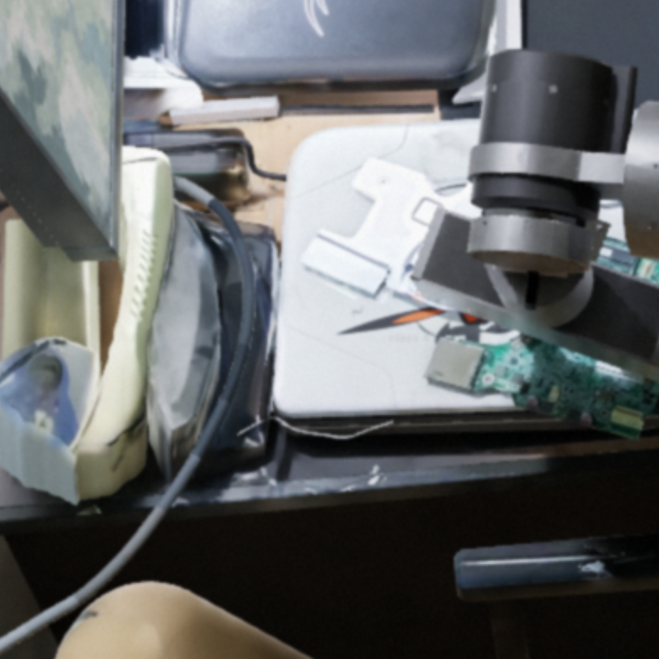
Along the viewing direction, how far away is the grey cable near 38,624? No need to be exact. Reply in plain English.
In camera coordinates, the grey cable near 38,624 has a depth of 197 centimetres.
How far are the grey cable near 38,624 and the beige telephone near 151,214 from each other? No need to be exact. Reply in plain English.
The vector from the grey cable near 38,624 to the beige telephone near 151,214 has a length of 28 centimetres.
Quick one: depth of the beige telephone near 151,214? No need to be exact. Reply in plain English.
From where the picture was taken, the beige telephone near 151,214 is about 212 centimetres away.
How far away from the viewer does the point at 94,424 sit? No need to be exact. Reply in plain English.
The camera depth at the point at 94,424 is 208 centimetres.
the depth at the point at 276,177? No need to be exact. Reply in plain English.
Measured from the camera, the point at 276,177 is 219 centimetres away.
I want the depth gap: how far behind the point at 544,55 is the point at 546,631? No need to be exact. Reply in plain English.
The depth of the point at 546,631 exceeds that of the point at 544,55 by 70 centimetres.
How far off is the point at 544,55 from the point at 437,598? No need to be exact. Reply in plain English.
The vector from the point at 437,598 to the point at 544,55 has a length of 71 centimetres.
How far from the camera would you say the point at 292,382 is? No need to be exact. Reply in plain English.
In camera coordinates, the point at 292,382 has a depth of 210 centimetres.
